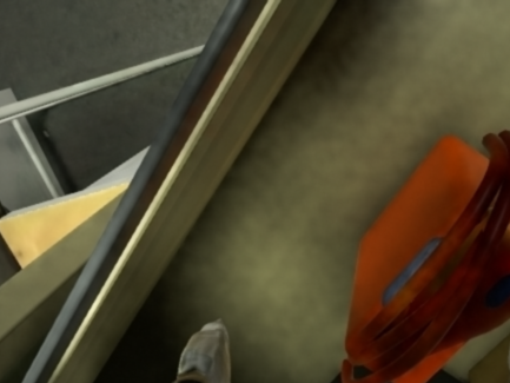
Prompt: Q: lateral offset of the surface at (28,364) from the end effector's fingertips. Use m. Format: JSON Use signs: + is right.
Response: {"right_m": -0.186}

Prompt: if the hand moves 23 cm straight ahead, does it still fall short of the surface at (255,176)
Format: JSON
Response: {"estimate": false}

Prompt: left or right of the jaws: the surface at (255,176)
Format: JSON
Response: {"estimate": "left"}

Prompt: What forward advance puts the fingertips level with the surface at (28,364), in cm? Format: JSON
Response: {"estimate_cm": 12.8}

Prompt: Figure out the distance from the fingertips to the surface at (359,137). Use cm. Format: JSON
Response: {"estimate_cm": 18.2}

